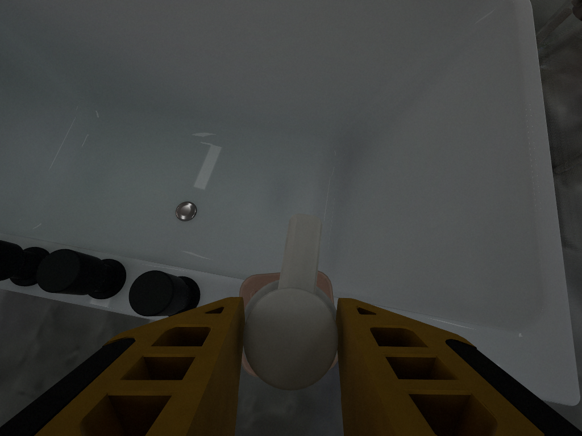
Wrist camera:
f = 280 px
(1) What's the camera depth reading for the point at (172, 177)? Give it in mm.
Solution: 940 millimeters from the camera.
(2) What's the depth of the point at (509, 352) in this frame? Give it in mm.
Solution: 337 millimeters, roughly.
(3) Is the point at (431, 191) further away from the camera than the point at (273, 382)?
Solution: yes
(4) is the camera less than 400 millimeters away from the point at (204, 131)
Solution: no
